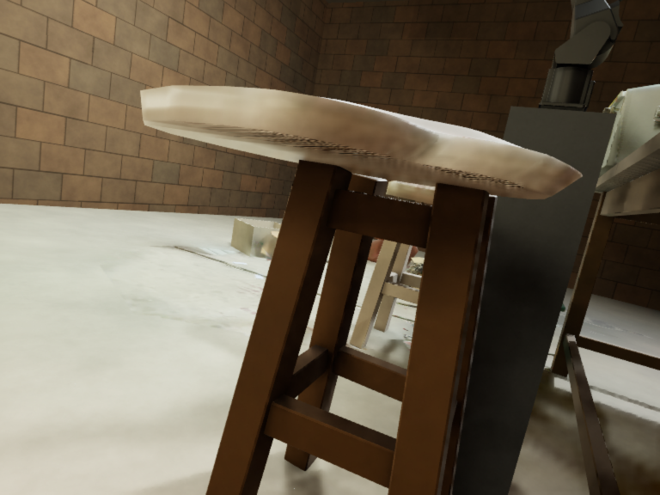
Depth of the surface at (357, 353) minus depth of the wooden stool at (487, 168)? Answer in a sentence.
Taking the wooden stool at (487, 168) as the reference, the surface at (357, 353) is farther away by 409 millimetres.
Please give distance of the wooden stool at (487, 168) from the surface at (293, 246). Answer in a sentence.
The segment joining the wooden stool at (487, 168) and the surface at (293, 246) has a length of 244 millimetres.
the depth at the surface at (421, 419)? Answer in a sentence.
In this image, the depth of the surface at (421, 419) is roughly 380 millimetres.
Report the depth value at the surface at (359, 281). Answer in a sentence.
Seen from the camera, the surface at (359, 281) lies at a depth of 614 millimetres.
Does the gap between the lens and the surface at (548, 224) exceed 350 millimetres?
yes
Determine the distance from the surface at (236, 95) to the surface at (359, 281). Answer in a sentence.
A straight line from the surface at (236, 95) to the surface at (359, 281) would be 452 millimetres long.
